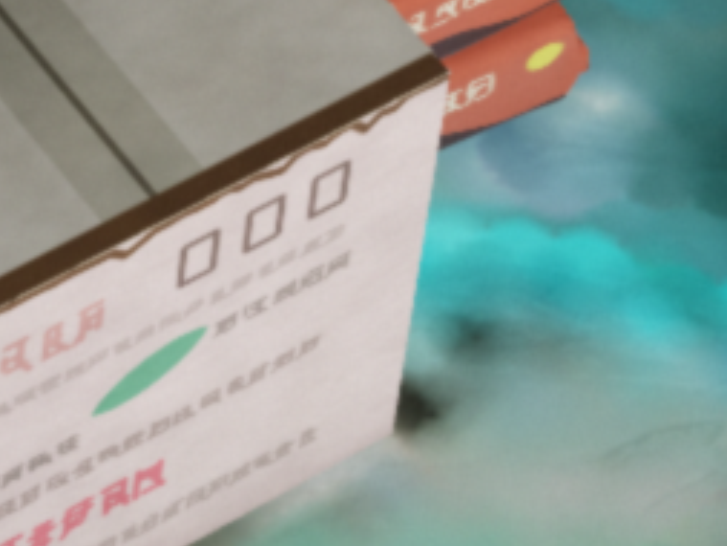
Please compute the straight-line distance between pixel column 245, row 349 and pixel column 12, row 466. Use m.
0.08 metres
Looking at this photo, what's the depth of pixel column 403, row 300? Use m.
1.89 metres
At what distance from the camera does pixel column 12, row 466 appear? Use m.
1.82 metres
How far is pixel column 403, row 300 to pixel column 47, row 495? Use m.
0.12 metres
Could you work out the distance between pixel column 234, row 326 and pixel column 176, row 521? Use m.
0.09 metres
what depth is pixel column 196, row 392 at
Use m.
1.85 metres
